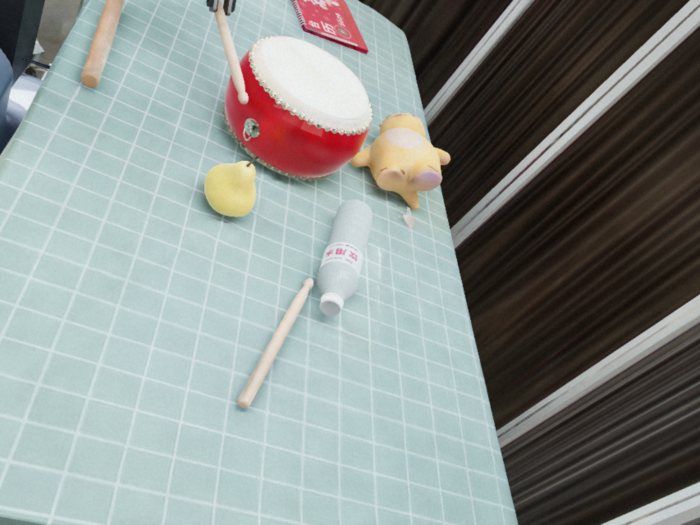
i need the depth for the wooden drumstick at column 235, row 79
865mm
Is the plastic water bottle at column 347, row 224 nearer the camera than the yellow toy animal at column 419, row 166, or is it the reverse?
the plastic water bottle
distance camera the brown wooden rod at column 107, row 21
963mm
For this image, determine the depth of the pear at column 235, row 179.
822mm
